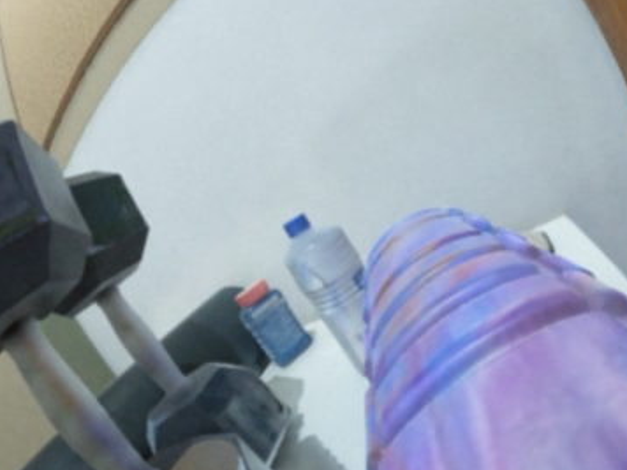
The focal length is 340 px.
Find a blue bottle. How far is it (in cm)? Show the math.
Location: (272, 314)
Edges: (257, 343), (295, 315)
Apparent size = √((295 - 257)² + (343 - 315)²) = 47 px
Physical size ≈ 7.1 cm
Distance = focal length × physical size / apparent size = 340 × 7.1 / 47 = 51.4 cm
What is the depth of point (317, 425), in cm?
31.3
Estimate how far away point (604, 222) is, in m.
0.41
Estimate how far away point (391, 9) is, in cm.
36.1
